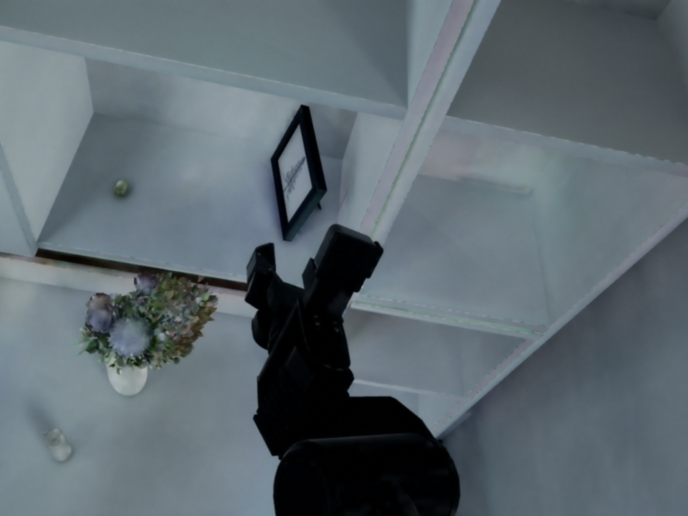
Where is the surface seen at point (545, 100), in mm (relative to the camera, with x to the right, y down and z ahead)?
(194, -152, 579)

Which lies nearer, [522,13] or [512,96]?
[512,96]

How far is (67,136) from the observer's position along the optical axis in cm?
77.2

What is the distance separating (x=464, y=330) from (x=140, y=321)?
576 millimetres

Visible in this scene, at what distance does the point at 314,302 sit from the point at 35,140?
41.4cm

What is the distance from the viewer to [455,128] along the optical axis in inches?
21.44

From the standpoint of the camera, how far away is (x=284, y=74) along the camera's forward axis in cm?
51.7

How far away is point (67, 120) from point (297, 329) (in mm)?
473

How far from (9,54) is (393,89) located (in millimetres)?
383

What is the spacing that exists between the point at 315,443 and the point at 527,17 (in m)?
0.52

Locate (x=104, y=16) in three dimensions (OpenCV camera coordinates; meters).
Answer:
(-0.212, -0.215, 0.509)

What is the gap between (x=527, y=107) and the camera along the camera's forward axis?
56.6cm

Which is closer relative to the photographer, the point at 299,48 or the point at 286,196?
the point at 299,48

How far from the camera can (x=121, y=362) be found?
0.95m

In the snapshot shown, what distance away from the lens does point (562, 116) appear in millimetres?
570

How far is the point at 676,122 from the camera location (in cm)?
60.5

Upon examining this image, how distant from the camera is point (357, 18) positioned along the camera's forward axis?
58.9cm

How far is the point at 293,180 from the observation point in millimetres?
814

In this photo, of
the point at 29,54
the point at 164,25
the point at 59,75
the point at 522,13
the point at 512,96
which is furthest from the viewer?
the point at 59,75

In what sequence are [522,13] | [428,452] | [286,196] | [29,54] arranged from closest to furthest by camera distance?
[428,452], [29,54], [522,13], [286,196]

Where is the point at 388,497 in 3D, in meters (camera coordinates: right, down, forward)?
(0.029, 0.158, 0.389)

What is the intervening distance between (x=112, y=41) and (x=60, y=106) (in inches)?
11.26
